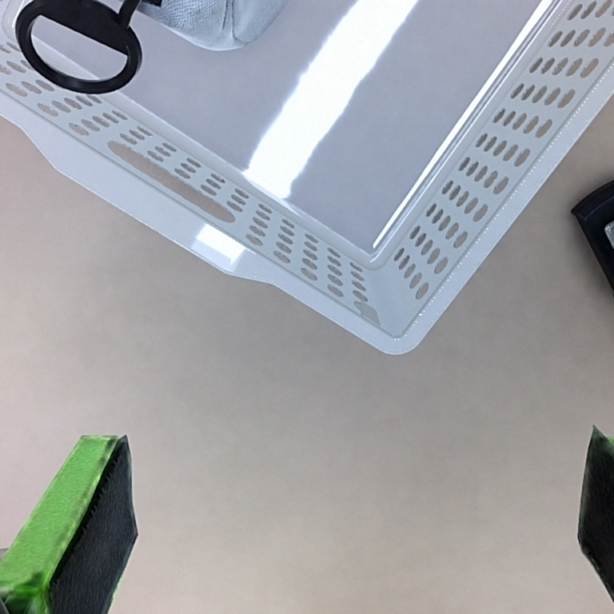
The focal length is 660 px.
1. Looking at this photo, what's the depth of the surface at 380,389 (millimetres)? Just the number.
334
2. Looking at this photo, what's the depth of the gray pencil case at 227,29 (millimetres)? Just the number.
240
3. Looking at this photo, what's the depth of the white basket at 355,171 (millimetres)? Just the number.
296
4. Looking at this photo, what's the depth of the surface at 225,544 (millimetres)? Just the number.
365
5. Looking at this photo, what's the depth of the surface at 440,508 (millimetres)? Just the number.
357
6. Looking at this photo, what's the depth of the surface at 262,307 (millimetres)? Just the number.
319
